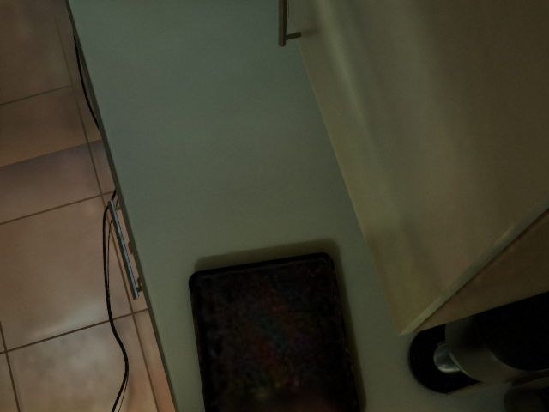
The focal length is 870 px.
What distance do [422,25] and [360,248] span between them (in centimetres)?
92.7

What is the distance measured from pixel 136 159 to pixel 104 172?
1002 millimetres

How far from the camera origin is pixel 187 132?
1.564 m

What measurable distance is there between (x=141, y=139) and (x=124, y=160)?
4.9 cm

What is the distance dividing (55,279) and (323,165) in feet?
3.808

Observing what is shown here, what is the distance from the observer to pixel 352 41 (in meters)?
0.823

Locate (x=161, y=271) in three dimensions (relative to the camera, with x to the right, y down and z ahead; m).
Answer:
(-0.193, 0.112, 1.493)

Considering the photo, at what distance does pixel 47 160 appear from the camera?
2.530 m

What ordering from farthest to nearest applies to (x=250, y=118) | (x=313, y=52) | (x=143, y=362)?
(x=143, y=362) > (x=250, y=118) > (x=313, y=52)

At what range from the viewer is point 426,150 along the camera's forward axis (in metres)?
0.681

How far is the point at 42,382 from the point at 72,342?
0.131 meters

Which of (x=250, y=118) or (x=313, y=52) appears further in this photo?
(x=250, y=118)

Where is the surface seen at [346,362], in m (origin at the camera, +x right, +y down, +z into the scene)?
(0.118, 0.257, 1.431)

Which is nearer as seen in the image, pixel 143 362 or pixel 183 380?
pixel 183 380

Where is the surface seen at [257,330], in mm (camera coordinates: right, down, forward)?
(-28, 208, 1463)

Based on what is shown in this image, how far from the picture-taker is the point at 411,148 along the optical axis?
72.5 cm

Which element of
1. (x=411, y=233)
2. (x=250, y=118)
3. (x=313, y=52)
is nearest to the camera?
(x=411, y=233)

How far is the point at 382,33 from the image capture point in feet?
2.329

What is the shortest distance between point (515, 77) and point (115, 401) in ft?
6.613

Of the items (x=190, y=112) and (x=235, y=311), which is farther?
(x=190, y=112)

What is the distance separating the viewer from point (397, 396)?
1435mm

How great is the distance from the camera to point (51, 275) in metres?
2.435

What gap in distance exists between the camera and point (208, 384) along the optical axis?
143.2 centimetres
